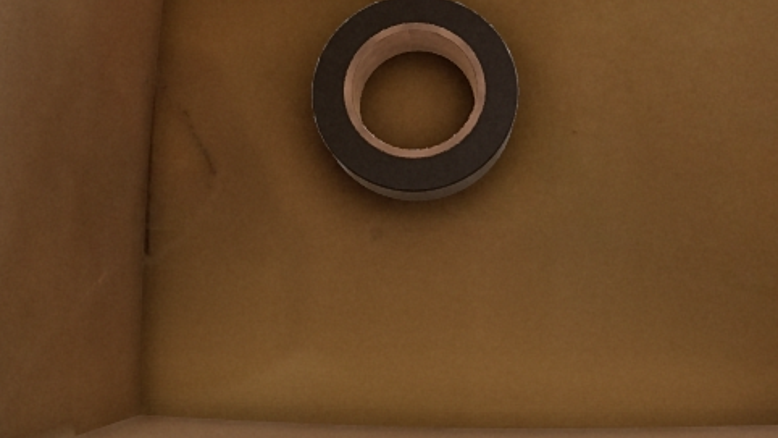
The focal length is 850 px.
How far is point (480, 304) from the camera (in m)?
0.252
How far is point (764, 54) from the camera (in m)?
0.253
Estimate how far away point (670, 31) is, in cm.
25.3
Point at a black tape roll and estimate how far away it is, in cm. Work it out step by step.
Position in the image: (380, 173)
Opposite edges: (311, 96), (518, 96)
Span in pixels = 518 − 311 = 207 px
Physical span ≈ 5.9 cm
Depth = focal length × physical span / span in pixels = 850 × 5.9 / 207 = 24.2 cm
